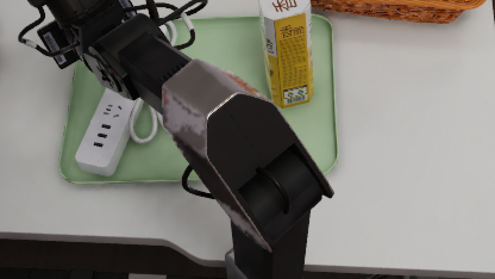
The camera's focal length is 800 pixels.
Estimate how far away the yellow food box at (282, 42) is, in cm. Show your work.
Real size ≈ 6.2 cm
Endpoints: (263, 45), (311, 39)
Apparent size = √((311 - 263)² + (45 - 39)²) = 48 px
Depth = focal length · real size / apparent size = 800 · 6.2 / 48 = 103.3 cm
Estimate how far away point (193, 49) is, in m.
1.19
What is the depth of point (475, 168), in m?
1.07
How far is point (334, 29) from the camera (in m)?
1.21
